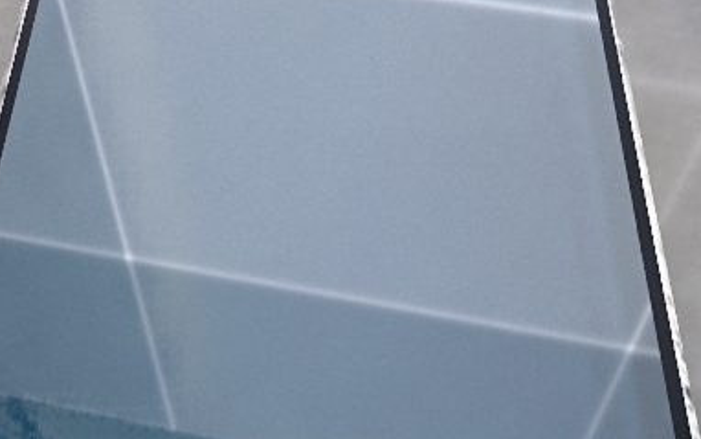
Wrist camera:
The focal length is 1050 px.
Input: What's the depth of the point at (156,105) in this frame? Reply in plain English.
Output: The point at (156,105) lies at roughly 4.8 inches from the camera.
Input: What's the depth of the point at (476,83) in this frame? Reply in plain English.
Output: The point at (476,83) lies at roughly 4.9 inches from the camera.
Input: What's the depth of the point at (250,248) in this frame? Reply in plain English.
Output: The point at (250,248) lies at roughly 4.3 inches from the camera.
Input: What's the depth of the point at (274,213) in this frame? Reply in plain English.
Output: The point at (274,213) lies at roughly 4.4 inches from the camera.
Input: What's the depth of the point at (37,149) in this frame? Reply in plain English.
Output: The point at (37,149) lies at roughly 4.6 inches from the camera.
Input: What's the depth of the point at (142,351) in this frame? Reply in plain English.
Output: The point at (142,351) lies at roughly 4.0 inches from the camera.
